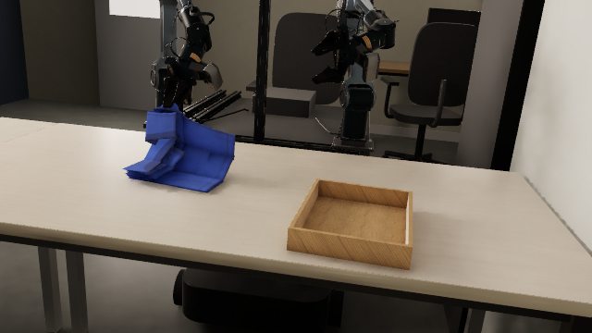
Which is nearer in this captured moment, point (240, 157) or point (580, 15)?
point (580, 15)

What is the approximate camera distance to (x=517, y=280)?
834 millimetres

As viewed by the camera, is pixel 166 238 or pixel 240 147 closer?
pixel 166 238

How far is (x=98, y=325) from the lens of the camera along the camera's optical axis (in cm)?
183.2

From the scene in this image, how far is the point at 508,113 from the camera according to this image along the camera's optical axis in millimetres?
1526

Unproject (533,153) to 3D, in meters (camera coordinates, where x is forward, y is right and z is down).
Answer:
(1.365, 0.646, -0.037)

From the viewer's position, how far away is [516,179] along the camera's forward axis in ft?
4.461

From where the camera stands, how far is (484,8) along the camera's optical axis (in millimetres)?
1952

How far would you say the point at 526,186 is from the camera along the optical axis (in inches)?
51.67

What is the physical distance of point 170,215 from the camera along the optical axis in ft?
3.234

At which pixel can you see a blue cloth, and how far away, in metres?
[180, 165], 1.218 metres

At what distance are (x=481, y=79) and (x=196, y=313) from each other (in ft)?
4.420

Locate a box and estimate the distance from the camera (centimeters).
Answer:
(378, 224), 100.4 centimeters

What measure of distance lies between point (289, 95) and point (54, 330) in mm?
1234

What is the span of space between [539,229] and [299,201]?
50.8cm

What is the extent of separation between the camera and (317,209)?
3.464ft

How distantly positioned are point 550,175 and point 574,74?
0.802 feet

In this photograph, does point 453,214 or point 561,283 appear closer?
point 561,283

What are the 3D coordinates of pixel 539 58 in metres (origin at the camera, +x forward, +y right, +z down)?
(1.400, 0.681, -0.301)
